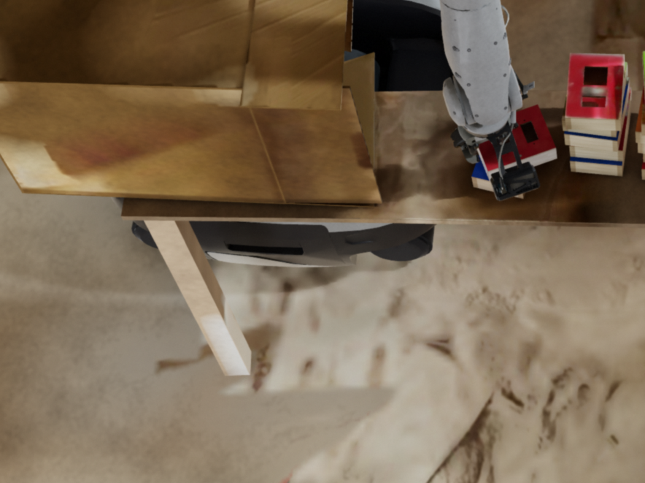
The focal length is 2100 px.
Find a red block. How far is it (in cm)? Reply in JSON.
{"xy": [596, 83], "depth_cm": 319.3}
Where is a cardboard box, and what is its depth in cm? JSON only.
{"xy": [71, 83], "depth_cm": 308.3}
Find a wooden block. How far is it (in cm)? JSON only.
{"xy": [609, 143], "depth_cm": 320.6}
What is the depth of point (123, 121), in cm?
317.5
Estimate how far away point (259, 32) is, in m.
3.06
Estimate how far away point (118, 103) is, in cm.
312.3
